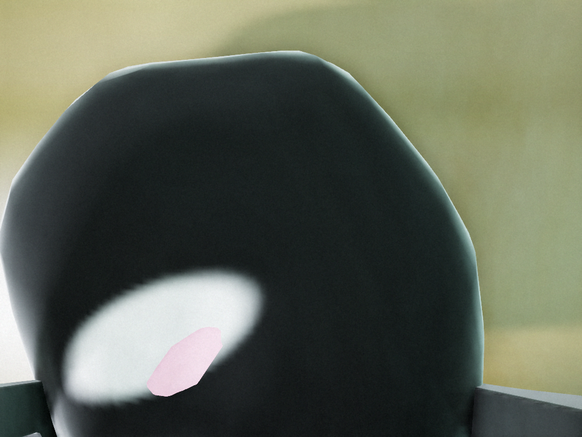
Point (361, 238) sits 8.8 cm from the camera.
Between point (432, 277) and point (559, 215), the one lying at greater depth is point (559, 215).
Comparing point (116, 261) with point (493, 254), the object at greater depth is point (493, 254).
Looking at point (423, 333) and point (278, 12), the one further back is point (278, 12).
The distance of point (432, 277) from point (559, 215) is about 7.4 cm.
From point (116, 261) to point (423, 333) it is 5.5 cm.
